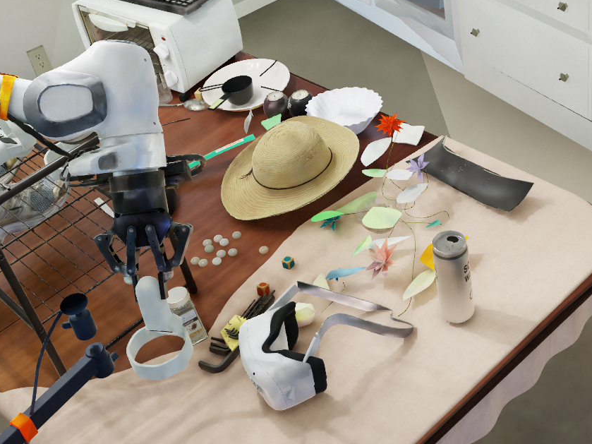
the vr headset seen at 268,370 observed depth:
1.50 m
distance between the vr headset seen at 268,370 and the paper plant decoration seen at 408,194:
0.49 m
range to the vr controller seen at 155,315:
1.31 m
